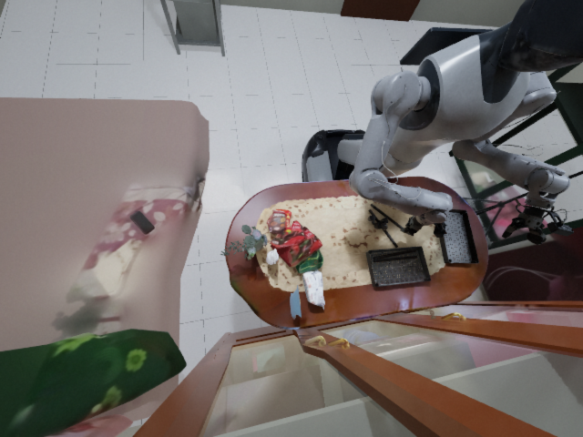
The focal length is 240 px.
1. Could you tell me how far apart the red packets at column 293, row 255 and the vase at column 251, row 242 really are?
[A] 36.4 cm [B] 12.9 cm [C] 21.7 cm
[C]
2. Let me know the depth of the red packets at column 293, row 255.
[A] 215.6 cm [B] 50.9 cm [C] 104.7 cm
[C]
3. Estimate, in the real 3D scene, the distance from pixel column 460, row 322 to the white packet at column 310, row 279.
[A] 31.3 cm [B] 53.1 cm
[B]
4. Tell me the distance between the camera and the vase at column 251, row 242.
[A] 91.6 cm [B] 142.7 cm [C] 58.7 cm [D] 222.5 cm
[A]
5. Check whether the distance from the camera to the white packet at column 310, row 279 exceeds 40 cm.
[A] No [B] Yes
[B]
